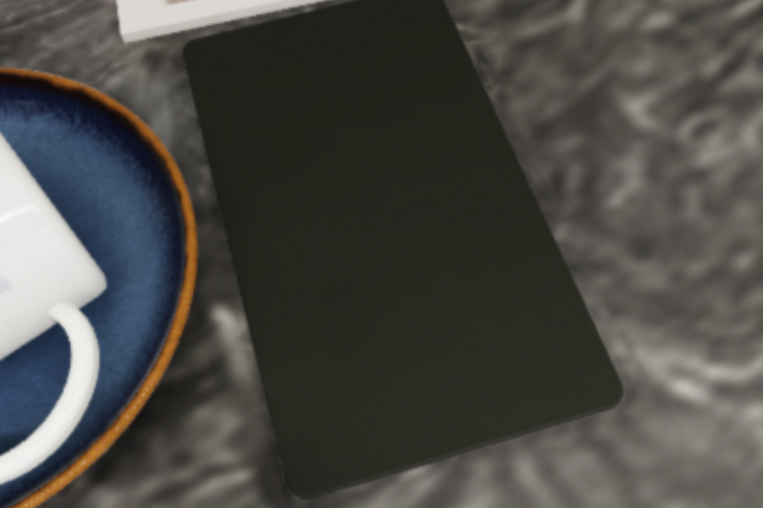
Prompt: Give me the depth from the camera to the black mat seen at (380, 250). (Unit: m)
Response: 0.337 meters

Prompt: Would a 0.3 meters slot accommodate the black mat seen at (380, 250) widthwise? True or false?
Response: true

